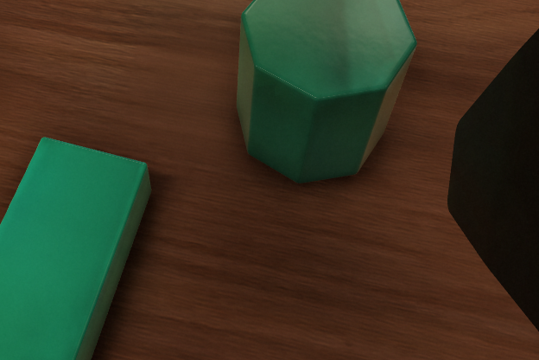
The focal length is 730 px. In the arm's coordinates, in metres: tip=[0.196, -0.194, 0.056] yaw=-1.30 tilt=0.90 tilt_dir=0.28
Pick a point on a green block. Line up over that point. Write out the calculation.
Green block: pixel (336, 42)
Spot straight below the gripper: (208, 353)
Error right in the picture ≈ 0.029 m
Error up in the picture ≈ 0.058 m
Picture right, in the arm's axes = (cos(yaw), sin(yaw)) = (cos(-1.30), sin(-1.30)) = (0.267, -0.964)
Picture up, in the arm's axes = (-sin(yaw), cos(yaw)) = (0.964, 0.267)
Move = error right × picture right + error up × picture up = 0.029 × (0.267, -0.964) + 0.058 × (0.964, 0.267) = (0.064, -0.012) m
New position = tip + move = (0.196, -0.194) + (0.064, -0.012) = (0.260, -0.206) m
Length of the move = √(0.064² + (-0.012)²) = 0.065 m
Already lined up (within 0.02 m)? 0.065 ≥ 0.02, so no
